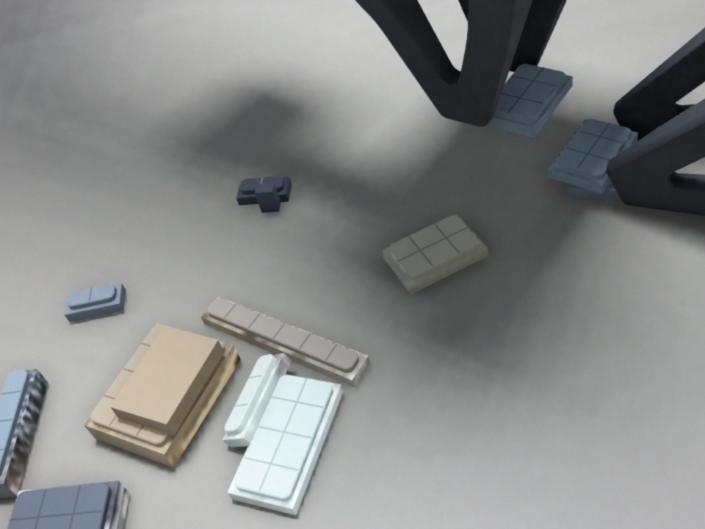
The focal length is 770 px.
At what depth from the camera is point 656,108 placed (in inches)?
8.37

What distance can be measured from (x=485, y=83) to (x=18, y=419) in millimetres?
140

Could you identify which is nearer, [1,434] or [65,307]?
[1,434]

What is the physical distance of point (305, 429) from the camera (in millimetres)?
174

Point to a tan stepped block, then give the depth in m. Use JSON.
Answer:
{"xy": [178, 365], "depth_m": 0.182}

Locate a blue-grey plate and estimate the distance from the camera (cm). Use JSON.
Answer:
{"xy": [531, 82], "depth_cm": 20.8}

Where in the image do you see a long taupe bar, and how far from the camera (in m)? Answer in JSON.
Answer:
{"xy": [277, 333], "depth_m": 0.194}

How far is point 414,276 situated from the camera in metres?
0.20

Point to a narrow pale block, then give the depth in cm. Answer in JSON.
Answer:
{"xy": [272, 365], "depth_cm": 18.5}

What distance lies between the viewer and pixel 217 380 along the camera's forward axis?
18.9 centimetres

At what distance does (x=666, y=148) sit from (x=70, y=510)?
0.16 meters

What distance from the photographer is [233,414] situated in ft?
0.59

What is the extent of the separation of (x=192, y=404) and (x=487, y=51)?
0.11 meters

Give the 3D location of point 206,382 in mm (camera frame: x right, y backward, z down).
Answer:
(-35, -186, 28)

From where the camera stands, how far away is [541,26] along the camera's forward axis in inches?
7.99

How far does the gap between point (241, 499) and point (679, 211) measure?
132mm

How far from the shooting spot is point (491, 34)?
17.2 cm

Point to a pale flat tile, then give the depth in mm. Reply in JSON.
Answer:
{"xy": [298, 401], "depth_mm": 179}

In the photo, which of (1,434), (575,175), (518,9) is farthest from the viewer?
(575,175)

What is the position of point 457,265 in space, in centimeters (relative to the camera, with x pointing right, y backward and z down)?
(2.8, -20.3, 0.0)

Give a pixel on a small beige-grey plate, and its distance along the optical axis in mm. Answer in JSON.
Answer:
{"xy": [433, 251], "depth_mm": 204}

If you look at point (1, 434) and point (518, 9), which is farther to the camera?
point (1, 434)

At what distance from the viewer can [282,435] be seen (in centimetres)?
17.4
